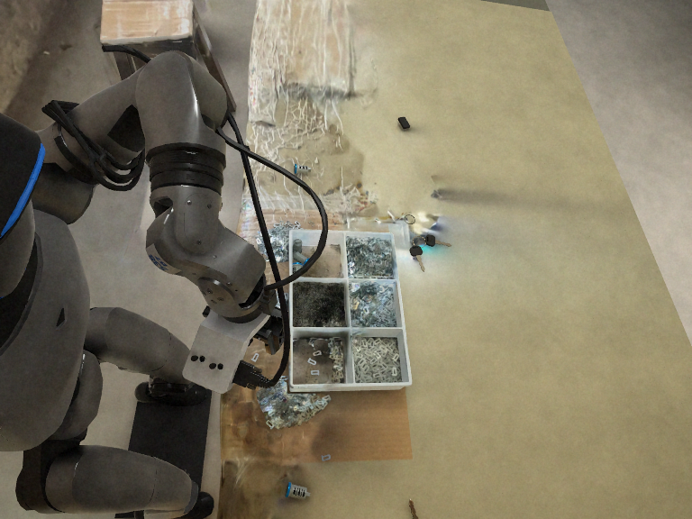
Prompt: Nearer to camera: the white compartment tray at column 334, row 270, or the surface at column 247, row 392?
Response: the surface at column 247, row 392

Prompt: Give me the range from the camera to the surface at column 159, row 307. Measure in cm.
Response: roughly 150.7 centimetres

Prompt: Which is farther away in this picture, the surface at column 237, row 483 or the surface at column 168, row 300?
Response: the surface at column 168, row 300

